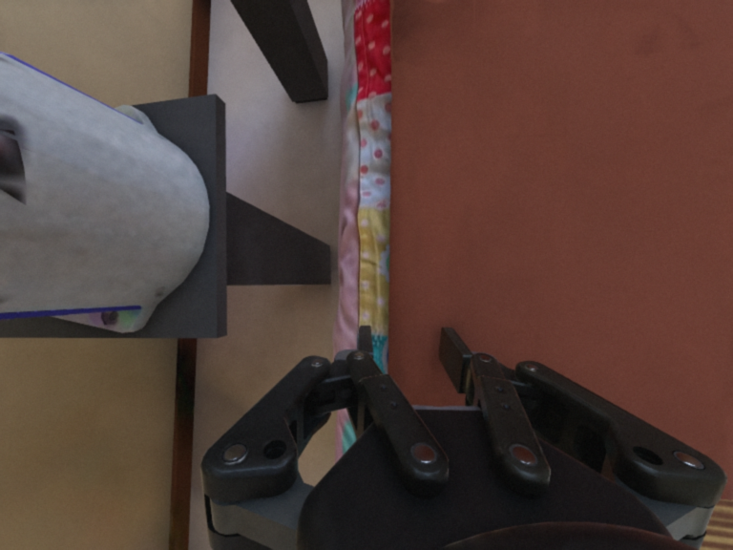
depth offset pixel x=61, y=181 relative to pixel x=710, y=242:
-3.0 cm.
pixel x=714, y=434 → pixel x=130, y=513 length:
105.5 cm.
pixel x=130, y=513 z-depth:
64.4 cm.
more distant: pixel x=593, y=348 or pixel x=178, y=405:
Pixel x=178, y=405.
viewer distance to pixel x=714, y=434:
15.6 cm.
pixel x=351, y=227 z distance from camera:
21.9 cm.
